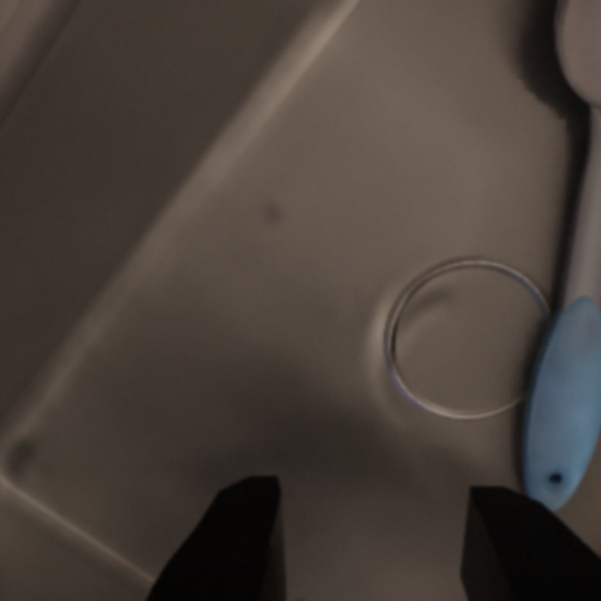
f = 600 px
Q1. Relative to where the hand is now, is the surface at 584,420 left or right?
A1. Right

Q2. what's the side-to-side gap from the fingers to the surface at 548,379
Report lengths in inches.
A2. 1.5 inches to the right

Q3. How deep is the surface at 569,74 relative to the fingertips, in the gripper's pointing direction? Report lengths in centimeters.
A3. Roughly 1.9 centimeters

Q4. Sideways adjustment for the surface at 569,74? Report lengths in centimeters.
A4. 3.5 centimeters to the right

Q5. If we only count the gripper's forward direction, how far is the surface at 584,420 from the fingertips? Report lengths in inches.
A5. Roughly 0.8 inches

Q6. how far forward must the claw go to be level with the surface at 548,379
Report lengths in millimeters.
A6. Roughly 21 millimeters

